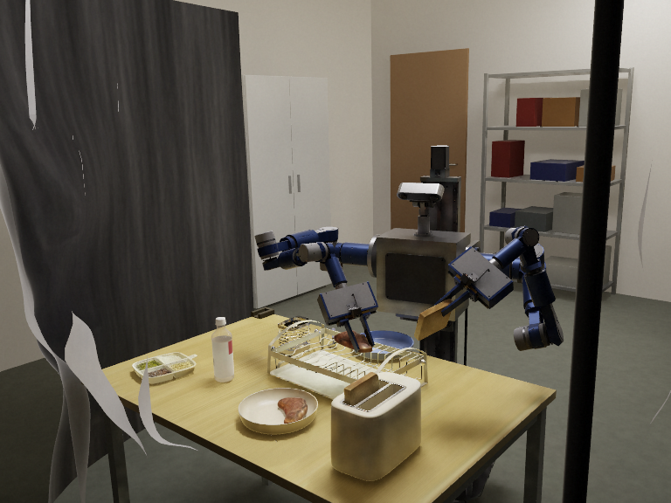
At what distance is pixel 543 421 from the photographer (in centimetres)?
175.6

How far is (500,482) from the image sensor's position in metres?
2.600

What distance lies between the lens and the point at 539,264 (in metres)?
1.678

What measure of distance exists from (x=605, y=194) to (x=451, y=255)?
1.441 m

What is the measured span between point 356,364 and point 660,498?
1.507 meters

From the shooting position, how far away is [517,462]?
274.3cm

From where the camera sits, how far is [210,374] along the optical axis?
1947 mm

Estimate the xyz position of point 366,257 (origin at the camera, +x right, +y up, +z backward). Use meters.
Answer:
(0.110, -0.020, -2.199)

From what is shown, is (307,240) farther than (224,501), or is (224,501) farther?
(224,501)

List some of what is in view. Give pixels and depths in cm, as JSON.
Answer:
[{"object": "white plate", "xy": [253, 416], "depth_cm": 166.4}, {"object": "bread slice", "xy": [425, 319], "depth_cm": 156.1}, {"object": "brown steak", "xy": [293, 408], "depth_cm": 165.9}, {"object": "white dish rack", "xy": [419, 357], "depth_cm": 184.3}, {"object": "water bottle", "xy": [224, 352], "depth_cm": 186.1}, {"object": "white toaster", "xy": [370, 431], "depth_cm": 132.1}]

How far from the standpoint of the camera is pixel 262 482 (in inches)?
103.70

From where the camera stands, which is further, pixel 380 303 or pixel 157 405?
pixel 380 303

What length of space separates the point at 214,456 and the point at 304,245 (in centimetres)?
150.1

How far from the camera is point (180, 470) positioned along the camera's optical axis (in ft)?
9.006

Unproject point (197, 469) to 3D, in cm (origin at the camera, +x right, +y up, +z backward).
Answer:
(-61.4, -96.7, -274.9)

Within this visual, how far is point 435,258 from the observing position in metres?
2.030

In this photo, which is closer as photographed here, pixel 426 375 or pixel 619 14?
pixel 619 14

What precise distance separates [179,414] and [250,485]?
108.1cm
